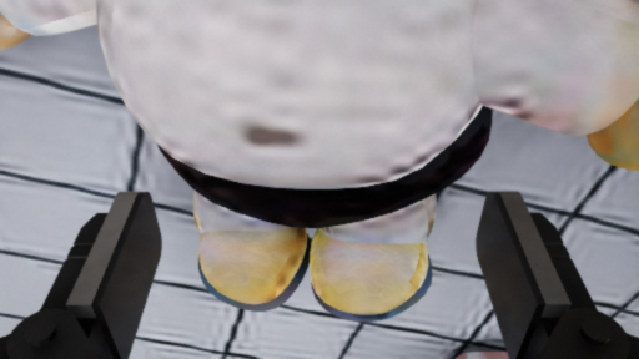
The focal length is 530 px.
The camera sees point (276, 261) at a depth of 0.15 meters.
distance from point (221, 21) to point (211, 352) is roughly 0.18 meters
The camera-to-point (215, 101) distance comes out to 0.10 meters.
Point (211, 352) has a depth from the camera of 0.23 meters.
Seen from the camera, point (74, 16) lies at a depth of 0.11 meters.
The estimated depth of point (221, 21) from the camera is 0.09 meters.
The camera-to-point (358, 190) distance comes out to 0.13 meters.
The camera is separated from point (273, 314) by 0.22 meters.
